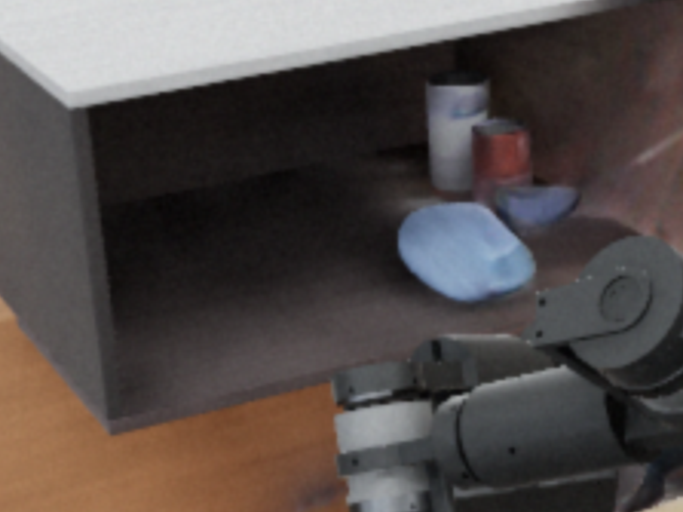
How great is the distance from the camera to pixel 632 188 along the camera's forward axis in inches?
80.81

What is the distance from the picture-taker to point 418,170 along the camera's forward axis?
7.510ft

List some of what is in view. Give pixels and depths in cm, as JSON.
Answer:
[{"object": "small blue-grey container", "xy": [552, 210], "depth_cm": 210.3}, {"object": "light blue rounded container", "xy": [479, 265], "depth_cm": 191.2}]

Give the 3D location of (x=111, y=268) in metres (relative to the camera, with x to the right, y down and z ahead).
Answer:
(-0.231, 0.013, 2.065)

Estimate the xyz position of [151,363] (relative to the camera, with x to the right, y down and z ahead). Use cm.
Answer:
(-17.0, 9.6, 183.5)

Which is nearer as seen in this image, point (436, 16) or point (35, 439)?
point (436, 16)

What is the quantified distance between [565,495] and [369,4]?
466 millimetres

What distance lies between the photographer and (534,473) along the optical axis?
4.424 ft

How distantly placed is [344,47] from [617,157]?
18.04 inches

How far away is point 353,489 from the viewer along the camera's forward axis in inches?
56.62

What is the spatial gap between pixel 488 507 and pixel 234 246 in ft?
1.515

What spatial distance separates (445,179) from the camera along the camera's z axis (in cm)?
221.4

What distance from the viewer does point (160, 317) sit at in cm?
193.5

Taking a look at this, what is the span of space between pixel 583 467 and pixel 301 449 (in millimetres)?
879

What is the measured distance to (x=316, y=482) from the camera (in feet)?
7.225

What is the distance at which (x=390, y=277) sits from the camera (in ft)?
6.533
